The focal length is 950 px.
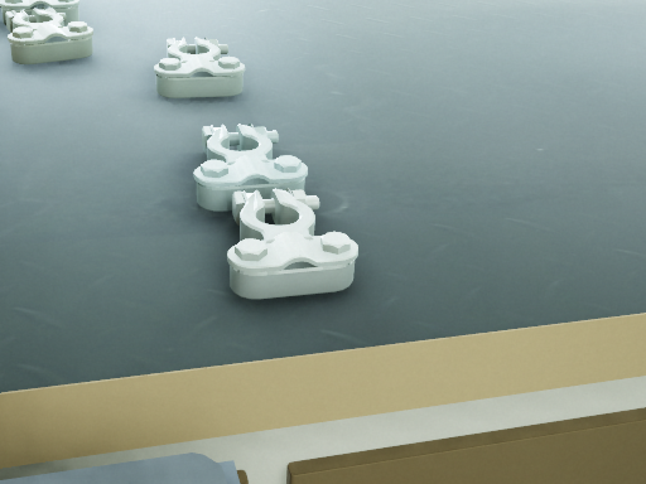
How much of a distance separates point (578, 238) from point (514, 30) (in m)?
0.286

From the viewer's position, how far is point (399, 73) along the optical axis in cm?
55.0

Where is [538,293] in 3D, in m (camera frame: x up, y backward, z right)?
(-0.019, -0.351, 0.080)

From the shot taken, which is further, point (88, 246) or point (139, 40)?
point (139, 40)

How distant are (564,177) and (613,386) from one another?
10.1 cm

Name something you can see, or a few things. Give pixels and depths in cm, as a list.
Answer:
- battery terminal clamp (258, 269): 32.8 cm

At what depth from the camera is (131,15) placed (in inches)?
24.30

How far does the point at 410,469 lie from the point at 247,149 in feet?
0.516

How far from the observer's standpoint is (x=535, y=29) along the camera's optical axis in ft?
2.105

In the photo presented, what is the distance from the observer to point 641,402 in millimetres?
406

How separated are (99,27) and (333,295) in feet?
1.077

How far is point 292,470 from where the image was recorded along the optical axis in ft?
1.187

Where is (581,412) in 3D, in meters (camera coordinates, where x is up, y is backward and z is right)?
(-0.072, -0.399, 0.109)

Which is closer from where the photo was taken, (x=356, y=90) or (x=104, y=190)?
(x=104, y=190)

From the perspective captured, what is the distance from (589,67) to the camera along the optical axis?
1.901ft

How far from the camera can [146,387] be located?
29.9 cm

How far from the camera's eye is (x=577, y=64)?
1.910 ft

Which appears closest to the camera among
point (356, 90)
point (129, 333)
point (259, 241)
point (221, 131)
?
point (129, 333)
